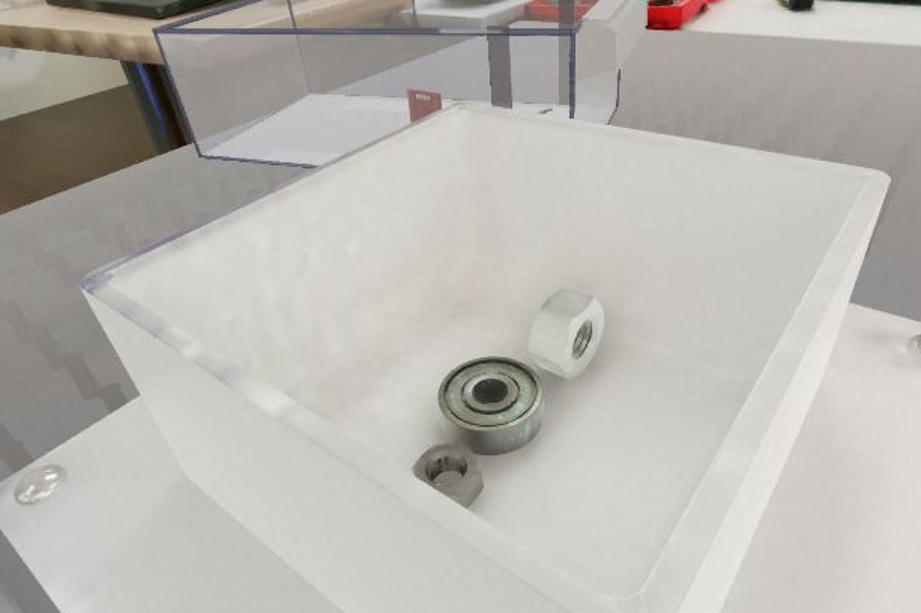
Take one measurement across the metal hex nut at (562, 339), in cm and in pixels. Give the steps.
Physical size ≈ 2.1 cm
Edge pixels: (550, 370), (582, 294)
Size in pixels = √((582 − 550)² + (370 − 294)²) = 82 px
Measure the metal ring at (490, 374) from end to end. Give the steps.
Physical size ≈ 2.3 cm
Edge pixels: (439, 405), (543, 405)
Size in pixels = 543 − 439 = 104 px
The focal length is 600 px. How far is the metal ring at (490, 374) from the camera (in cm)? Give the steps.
Distance from the camera = focal length × physical size / size in pixels = 600 × 2.3 / 104 = 13.3 cm
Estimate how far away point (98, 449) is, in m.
0.14
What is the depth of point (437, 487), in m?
0.12
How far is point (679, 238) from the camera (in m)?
0.15
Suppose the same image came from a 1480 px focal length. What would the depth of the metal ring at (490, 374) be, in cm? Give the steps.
Distance from the camera = focal length × physical size / size in pixels = 1480 × 2.3 / 104 = 32.7 cm
